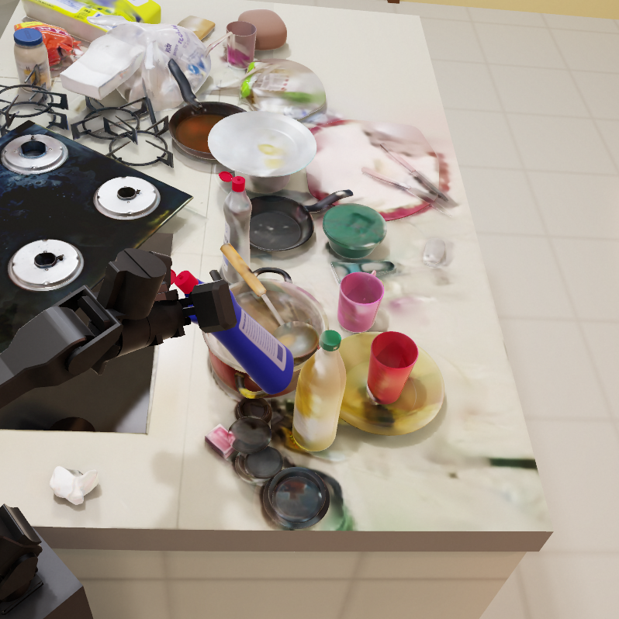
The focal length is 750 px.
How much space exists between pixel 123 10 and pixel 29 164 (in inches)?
27.31

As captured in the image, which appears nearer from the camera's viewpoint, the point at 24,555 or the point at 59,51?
the point at 24,555

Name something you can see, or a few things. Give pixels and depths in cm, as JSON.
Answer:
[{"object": "pink mug", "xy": [365, 302], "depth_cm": 151.3}, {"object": "blue cleaner bottle", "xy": [262, 347], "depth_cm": 109.2}, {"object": "small dark disc", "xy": [251, 428], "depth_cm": 128.9}]

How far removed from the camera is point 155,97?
1.904m

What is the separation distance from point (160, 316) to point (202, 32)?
145.7 cm

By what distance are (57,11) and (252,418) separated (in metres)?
1.392

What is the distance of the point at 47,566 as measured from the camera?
1131 millimetres

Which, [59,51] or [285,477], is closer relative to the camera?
[285,477]

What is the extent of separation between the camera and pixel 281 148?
171.3 cm

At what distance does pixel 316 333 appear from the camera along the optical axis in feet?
4.381

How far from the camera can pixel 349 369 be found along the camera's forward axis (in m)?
1.417

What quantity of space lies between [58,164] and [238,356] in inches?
32.13

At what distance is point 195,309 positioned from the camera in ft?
3.098

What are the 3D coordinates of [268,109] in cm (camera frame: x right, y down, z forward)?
(-10.5, -51.5, 194.1)

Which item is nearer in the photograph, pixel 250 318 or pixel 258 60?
pixel 250 318

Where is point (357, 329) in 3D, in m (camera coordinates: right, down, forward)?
(0.093, 0.039, 1.469)

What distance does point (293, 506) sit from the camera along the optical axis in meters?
1.199

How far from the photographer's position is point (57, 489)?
1177 millimetres
